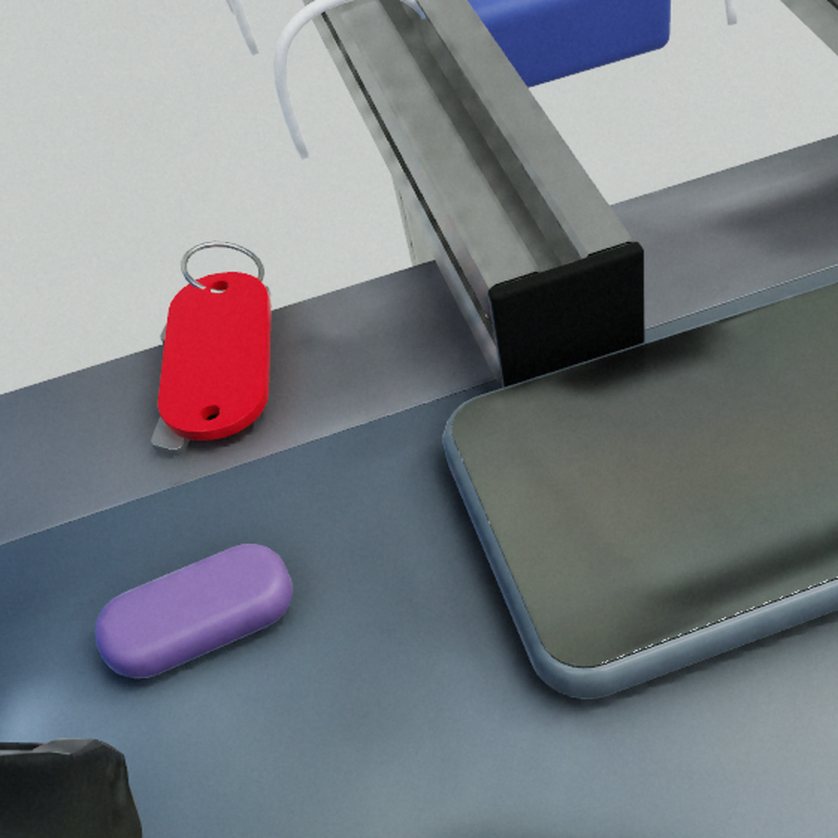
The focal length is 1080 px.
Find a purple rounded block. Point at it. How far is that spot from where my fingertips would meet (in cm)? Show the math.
Where the fingertips would meet: pixel (508, 729), depth ≈ 10.1 cm
Purple rounded block: pixel (165, 626), depth ≈ 18.3 cm
Ahead = object depth − fingertip depth = 18.3 − 10.1 = 8.2 cm
Right of the fingertips ≈ -6.2 cm
Down from the fingertips ≈ -0.3 cm
Straight-line distance = √(ahead² + right² + down²) = √(8.2² + (-6.2)² + (-0.3)²) = 10.3 cm
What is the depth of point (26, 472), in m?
0.22
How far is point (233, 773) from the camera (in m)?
0.18
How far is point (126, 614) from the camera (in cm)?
18.5
